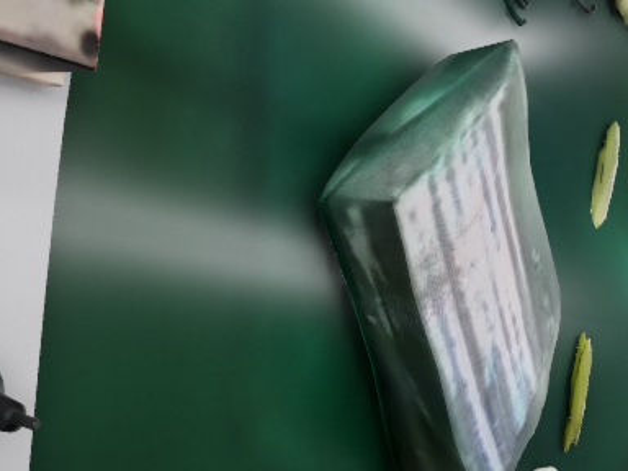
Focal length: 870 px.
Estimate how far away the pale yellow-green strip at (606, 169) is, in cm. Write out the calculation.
Actual span ~ 8.6 cm
Edge pixels: (596, 228), (615, 121)
Span in pixels = sqrt((615 - 596)**2 + (228 - 121)**2) = 109 px
Depth = focal length * actual span / span in pixels = 870 * 8.6 / 109 = 68.6 cm
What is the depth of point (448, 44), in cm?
46.0
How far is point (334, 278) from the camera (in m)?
0.390
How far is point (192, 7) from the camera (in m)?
0.304
